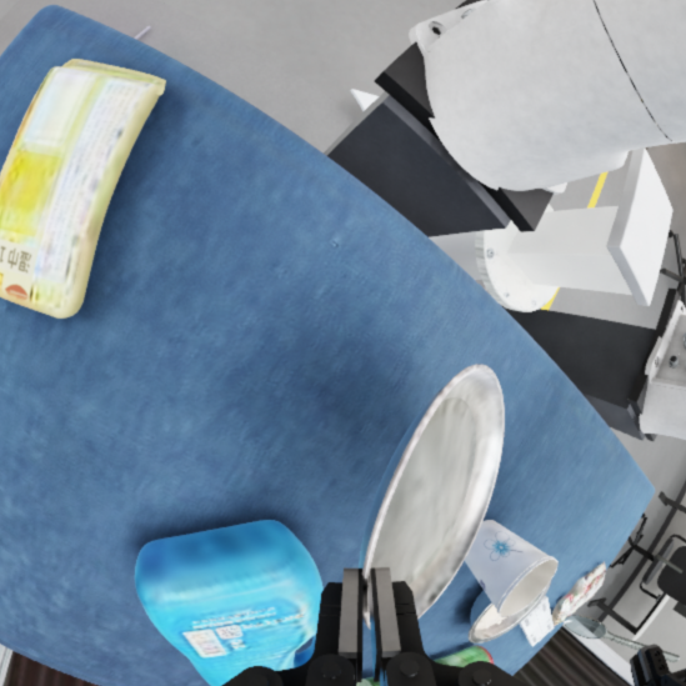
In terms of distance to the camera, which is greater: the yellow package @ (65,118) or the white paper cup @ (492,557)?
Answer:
The white paper cup sits farther back.
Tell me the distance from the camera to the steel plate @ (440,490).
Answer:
I'd say 168 mm.
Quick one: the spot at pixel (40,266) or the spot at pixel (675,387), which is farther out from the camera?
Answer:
The spot at pixel (675,387) is more distant.
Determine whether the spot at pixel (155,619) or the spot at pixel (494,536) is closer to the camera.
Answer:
The spot at pixel (155,619) sits closer.
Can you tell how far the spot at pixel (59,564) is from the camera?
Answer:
Approximately 186 mm.
